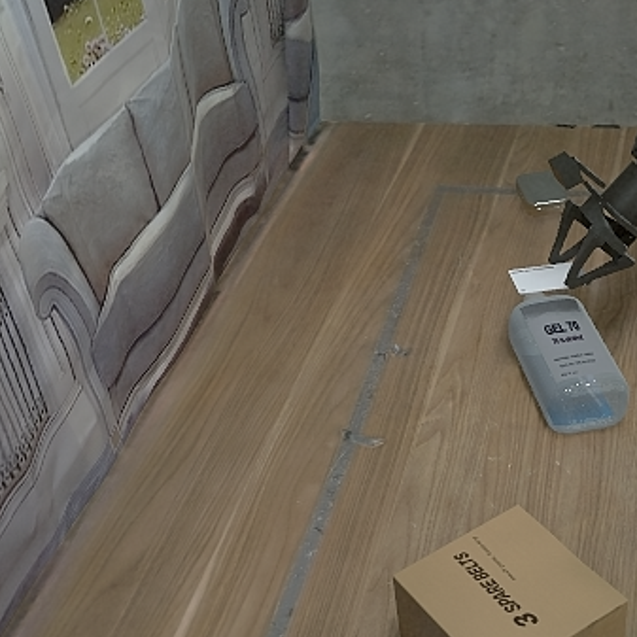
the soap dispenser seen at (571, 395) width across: 0.10 m.
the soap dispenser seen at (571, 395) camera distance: 1.25 m.
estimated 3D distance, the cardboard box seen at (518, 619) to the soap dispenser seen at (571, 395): 0.34 m.
